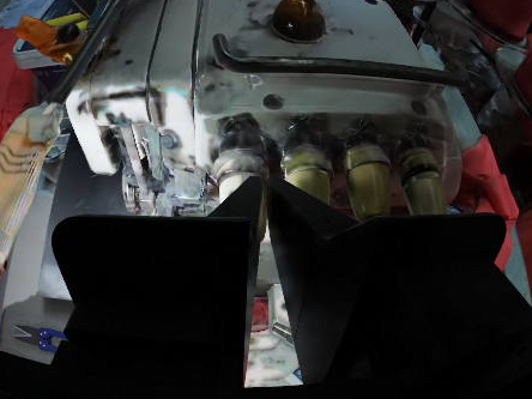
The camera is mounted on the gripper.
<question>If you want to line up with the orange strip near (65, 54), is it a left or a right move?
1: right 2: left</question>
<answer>2</answer>
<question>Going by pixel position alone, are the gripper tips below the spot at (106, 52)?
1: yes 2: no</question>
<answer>1</answer>
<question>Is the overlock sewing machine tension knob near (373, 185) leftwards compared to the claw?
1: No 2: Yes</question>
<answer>1</answer>
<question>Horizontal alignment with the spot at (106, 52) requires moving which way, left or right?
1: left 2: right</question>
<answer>1</answer>
